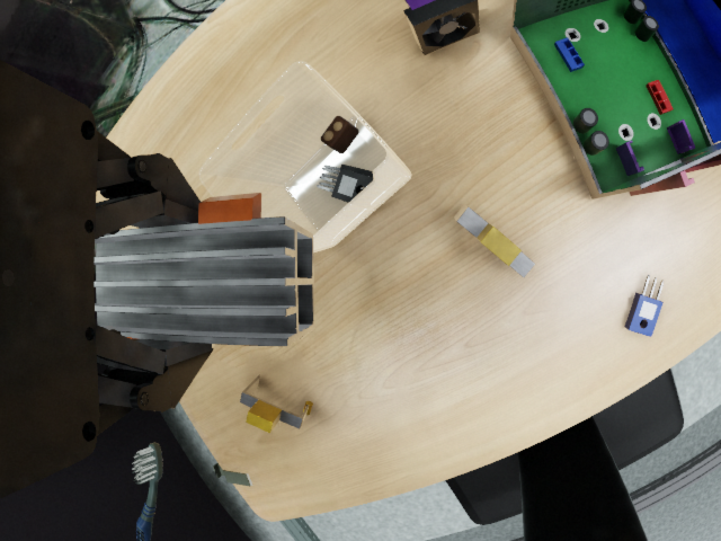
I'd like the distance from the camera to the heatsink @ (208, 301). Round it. 15 cm.
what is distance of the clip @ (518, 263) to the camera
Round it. 26 cm.
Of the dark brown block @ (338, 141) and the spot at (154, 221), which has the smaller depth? The spot at (154, 221).
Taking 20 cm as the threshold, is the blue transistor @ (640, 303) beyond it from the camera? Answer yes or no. Yes.
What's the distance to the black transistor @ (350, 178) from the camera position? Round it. 30 cm.
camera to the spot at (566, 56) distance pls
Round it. 23 cm.
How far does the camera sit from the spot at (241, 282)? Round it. 13 cm.
